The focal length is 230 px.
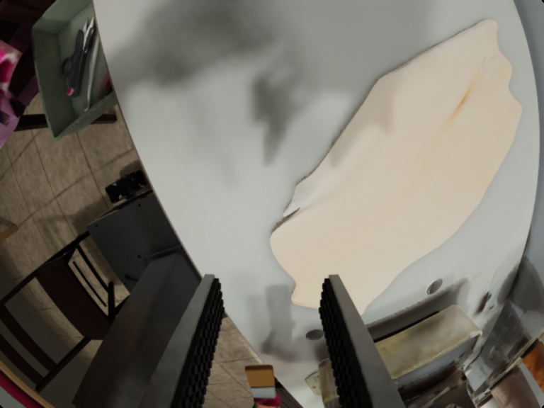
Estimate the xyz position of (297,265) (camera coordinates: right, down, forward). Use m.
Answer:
(0.025, 0.060, 0.223)

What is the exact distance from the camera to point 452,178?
19.6cm

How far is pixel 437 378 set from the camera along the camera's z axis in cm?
20.3

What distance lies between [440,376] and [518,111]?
1.242ft

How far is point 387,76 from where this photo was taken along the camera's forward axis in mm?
162

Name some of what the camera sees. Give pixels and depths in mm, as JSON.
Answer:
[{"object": "dark grey thread snips", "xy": [77, 69], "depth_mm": 207}, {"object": "brown-handled brush", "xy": [265, 387], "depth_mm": 178}]

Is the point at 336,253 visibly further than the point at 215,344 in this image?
Yes

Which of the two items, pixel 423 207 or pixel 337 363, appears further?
pixel 423 207

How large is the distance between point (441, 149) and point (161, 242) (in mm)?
768

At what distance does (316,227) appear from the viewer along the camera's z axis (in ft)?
0.681

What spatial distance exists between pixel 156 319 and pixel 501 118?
0.733 metres

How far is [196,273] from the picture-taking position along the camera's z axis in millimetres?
741

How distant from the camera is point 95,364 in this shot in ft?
1.027

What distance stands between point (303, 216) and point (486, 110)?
0.245 m

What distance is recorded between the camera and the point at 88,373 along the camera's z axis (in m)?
0.288

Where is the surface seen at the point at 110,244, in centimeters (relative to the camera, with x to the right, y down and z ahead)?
(-59.1, 14.7, 70.5)

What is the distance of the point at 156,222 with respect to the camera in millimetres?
680

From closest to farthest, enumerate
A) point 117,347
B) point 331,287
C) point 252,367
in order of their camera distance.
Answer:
point 331,287, point 252,367, point 117,347
